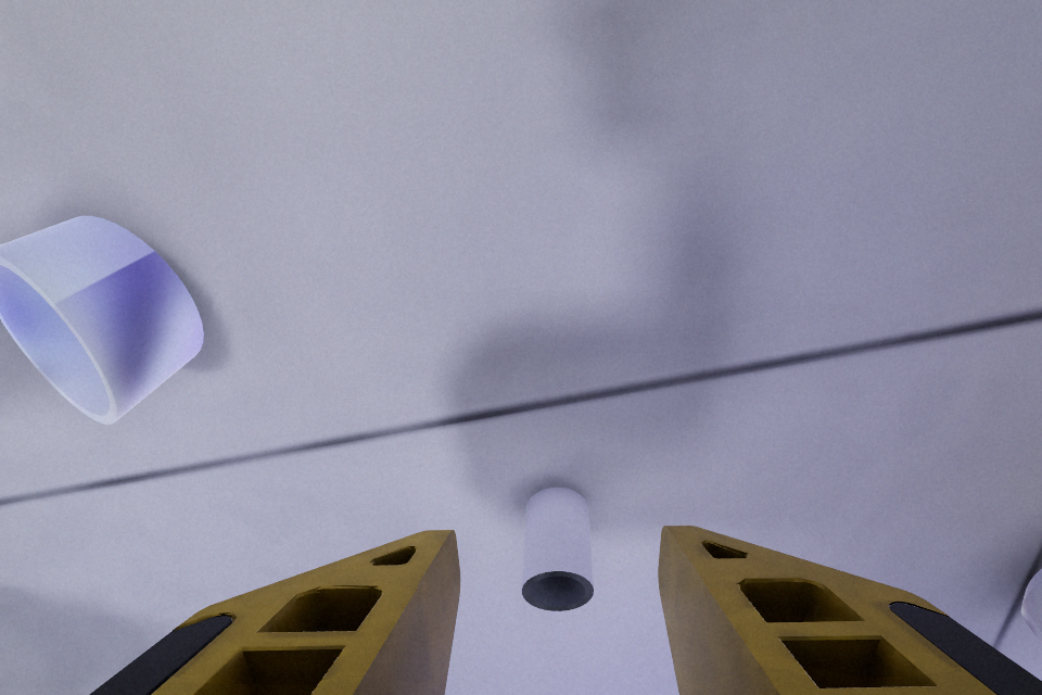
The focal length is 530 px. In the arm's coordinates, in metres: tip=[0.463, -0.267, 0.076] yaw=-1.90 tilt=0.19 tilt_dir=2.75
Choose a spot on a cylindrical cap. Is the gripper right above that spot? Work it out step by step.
Cylindrical cap: at (562, 545)
Going straight down, the gripper lands at: (557, 416)
Gap right in the picture ≈ 0.001 m
Gap up in the picture ≈ -0.022 m
Picture right, in the arm's axes = (cos(yaw), sin(yaw)) = (cos(-1.90), sin(-1.90)) = (-0.323, -0.946)
Picture up, in the arm's axes = (-sin(yaw), cos(yaw)) = (0.946, -0.323)
Move = gap right × picture right + gap up × picture up = 0.001 × (-0.323, -0.946) + (-0.022) × (0.946, -0.323) = (-0.021, 0.006) m
New position = tip + move = (0.463, -0.267) + (-0.021, 0.006) = (0.442, -0.261) m
Distance to move = √((-0.021)² + 0.006²) = 0.022 m
Lined up (within 0.02 m)? 0.022 ≥ 0.02, so no
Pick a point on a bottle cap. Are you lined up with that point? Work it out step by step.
Bottle cap: at (134, 306)
Going straight down, the gripper lands at: (557, 416)
Gap right in the picture ≈ -0.073 m
Gap up in the picture ≈ 0.037 m
Picture right, in the arm's axes = (cos(yaw), sin(yaw)) = (cos(-1.90), sin(-1.90)) = (-0.323, -0.946)
Picture up, in the arm's axes = (-sin(yaw), cos(yaw)) = (0.946, -0.323)
Move = gap right × picture right + gap up × picture up = -0.073 × (-0.323, -0.946) + 0.037 × (0.946, -0.323) = (0.059, 0.057) m
New position = tip + move = (0.463, -0.267) + (0.059, 0.057) = (0.522, -0.210) m
Distance to move = √(0.059² + 0.057²) = 0.082 m
Lined up (within 0.02 m)? 0.082 ≥ 0.02, so no
